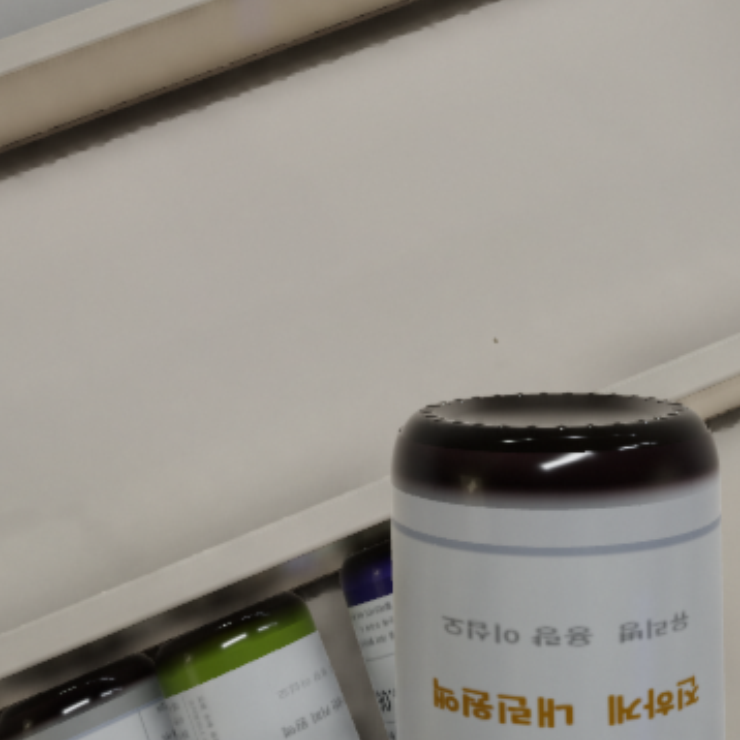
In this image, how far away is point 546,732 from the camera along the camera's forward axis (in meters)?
0.07

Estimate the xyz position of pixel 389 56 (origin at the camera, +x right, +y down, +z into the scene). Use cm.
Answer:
(0.4, -5.7, 20.1)

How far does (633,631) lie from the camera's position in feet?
0.23

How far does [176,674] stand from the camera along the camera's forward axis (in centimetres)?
16.3

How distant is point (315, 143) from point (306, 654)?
0.09m

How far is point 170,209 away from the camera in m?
0.20

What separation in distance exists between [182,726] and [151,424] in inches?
1.99

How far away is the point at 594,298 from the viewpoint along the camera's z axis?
0.630 feet

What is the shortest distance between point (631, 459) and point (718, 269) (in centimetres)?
13.1

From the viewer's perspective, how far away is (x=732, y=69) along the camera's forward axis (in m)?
0.20

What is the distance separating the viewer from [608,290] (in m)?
0.19

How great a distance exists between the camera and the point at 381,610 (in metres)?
0.16

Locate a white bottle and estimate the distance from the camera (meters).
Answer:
(519,654), 0.072 meters

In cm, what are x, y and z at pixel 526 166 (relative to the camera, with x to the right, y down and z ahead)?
(2.8, -3.6, 19.7)
